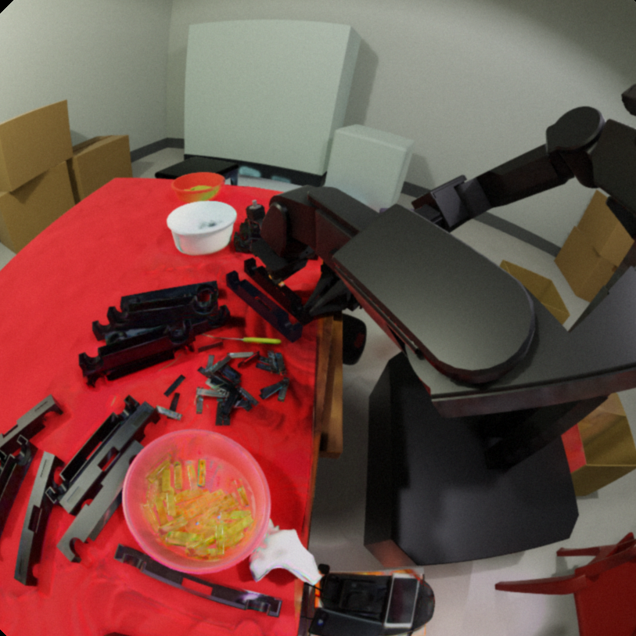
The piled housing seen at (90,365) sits thirty-nine centimetres from the camera.
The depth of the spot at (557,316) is one hundred nineteen centimetres.
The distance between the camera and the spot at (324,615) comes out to forty-three centimetres.
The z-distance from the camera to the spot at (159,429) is thirty-seven centimetres.
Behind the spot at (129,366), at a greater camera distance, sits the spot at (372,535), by twenty-one centimetres.
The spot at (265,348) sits fifty centimetres from the camera.
